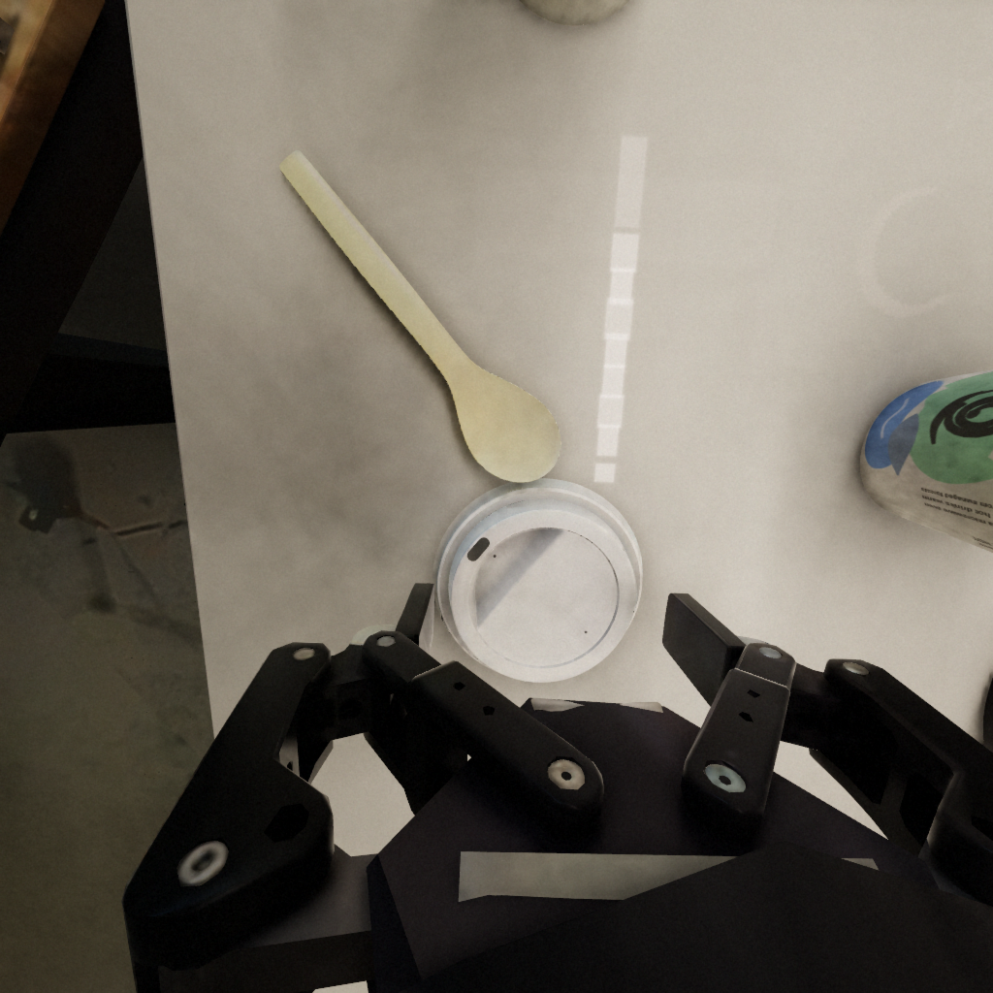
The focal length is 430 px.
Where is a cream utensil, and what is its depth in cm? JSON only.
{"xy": [521, 424], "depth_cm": 17.2}
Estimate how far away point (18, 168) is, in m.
0.270
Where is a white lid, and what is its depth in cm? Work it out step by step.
Position in the image: (567, 534)
Edge pixels: (446, 532), (630, 624)
Size in pixels = sqrt((630 - 446)^2 + (624 - 532)^2) = 206 px
Physical size: about 8.5 cm
Distance from the camera = focal length * physical size / size in pixels = 430 * 8.5 / 206 = 17.7 cm
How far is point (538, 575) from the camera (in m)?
0.171
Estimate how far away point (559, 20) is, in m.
0.145
